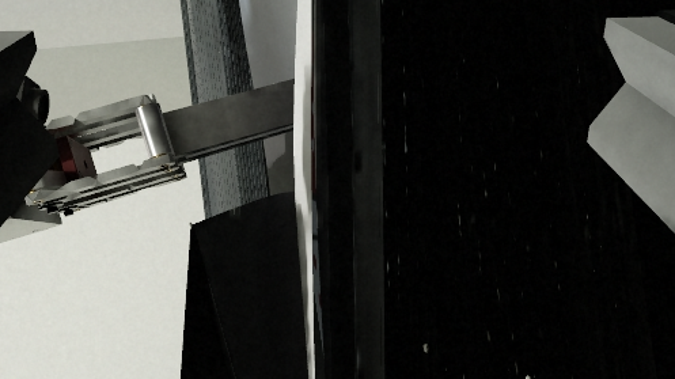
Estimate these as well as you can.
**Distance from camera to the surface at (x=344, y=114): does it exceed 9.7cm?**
Yes.

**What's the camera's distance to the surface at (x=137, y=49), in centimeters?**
Relative to the camera, the surface at (x=137, y=49) sits at a depth of 120.5cm.

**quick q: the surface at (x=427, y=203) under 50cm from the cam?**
Yes.

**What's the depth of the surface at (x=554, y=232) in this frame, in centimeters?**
The depth of the surface at (x=554, y=232) is 28.9cm.

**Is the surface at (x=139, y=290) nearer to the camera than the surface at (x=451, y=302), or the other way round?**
Between the surface at (x=451, y=302) and the surface at (x=139, y=290), the one closer to the camera is the surface at (x=451, y=302).

